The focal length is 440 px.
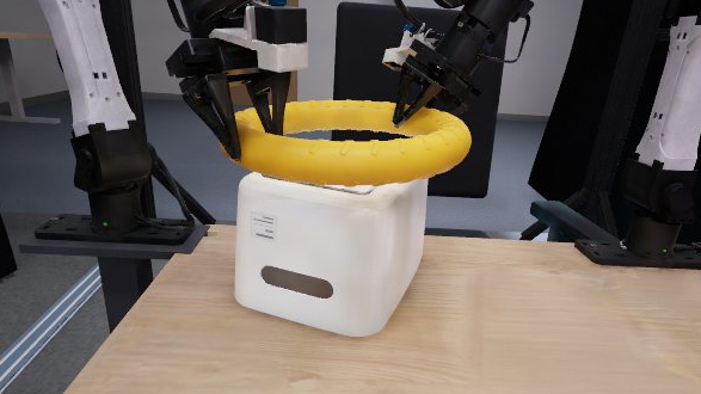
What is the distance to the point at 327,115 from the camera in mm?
604

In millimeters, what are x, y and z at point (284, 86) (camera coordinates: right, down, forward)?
(-63, -105, 424)

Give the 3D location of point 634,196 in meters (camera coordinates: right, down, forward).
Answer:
(0.422, -0.001, 0.638)

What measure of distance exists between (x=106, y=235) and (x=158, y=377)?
0.990ft

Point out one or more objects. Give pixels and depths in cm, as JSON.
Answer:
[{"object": "yellow ring", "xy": [443, 148], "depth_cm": 41.1}]

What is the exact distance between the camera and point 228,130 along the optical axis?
0.403 meters

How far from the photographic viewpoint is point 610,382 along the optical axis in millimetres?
399

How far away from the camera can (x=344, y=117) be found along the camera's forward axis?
23.91 inches

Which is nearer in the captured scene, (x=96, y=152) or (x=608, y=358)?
(x=608, y=358)

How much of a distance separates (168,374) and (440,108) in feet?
3.103

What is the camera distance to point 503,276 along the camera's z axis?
58.6 cm

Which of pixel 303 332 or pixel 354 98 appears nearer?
pixel 303 332

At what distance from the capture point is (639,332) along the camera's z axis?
480mm

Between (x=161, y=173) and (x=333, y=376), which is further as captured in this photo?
(x=161, y=173)

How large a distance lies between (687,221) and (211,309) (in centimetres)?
65.0

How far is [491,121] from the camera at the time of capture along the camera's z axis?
3.792 ft

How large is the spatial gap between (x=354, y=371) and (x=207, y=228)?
372 mm

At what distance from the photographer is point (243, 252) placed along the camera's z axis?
0.461m
